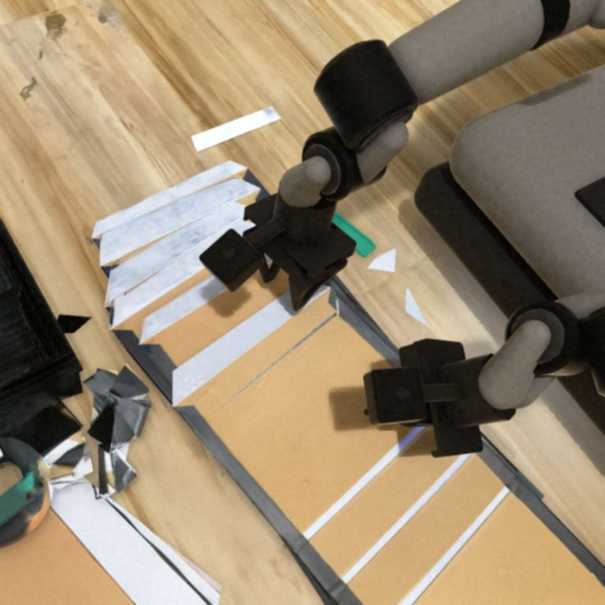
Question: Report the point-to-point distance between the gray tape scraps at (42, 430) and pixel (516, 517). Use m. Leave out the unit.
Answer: 0.486

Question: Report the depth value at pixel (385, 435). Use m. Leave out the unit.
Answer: 0.613

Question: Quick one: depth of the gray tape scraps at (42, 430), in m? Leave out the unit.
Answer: 0.583

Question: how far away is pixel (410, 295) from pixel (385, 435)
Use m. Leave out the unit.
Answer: 0.187

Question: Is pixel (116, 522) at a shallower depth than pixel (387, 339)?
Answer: yes

